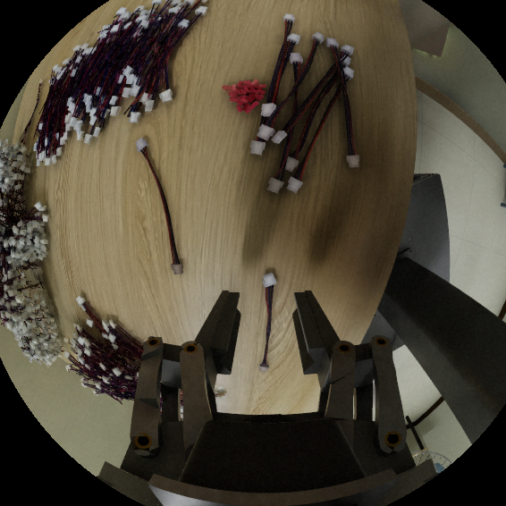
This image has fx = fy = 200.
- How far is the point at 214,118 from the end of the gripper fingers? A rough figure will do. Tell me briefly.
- 15 centimeters away.
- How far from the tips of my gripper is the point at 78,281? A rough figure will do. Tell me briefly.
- 24 centimeters.
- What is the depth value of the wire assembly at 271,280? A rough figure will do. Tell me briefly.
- 16 centimeters or so.
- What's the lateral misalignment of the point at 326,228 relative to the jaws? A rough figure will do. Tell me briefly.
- 5 centimeters right or so.
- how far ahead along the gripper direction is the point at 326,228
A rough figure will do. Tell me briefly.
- 3 centimeters in the pointing direction.
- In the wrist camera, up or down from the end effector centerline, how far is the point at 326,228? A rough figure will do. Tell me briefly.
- 5 centimeters up relative to the gripper axis.
